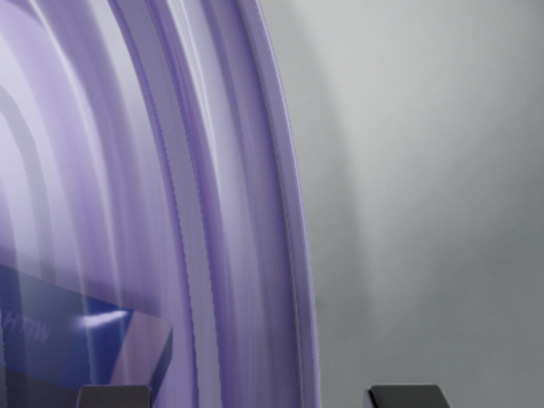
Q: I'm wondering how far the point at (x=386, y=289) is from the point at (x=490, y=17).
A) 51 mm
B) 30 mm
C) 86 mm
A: A
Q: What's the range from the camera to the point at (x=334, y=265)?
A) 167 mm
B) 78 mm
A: A
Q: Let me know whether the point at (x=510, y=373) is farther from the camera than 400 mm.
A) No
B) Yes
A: A
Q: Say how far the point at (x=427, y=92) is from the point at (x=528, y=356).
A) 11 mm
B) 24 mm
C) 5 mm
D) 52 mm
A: D
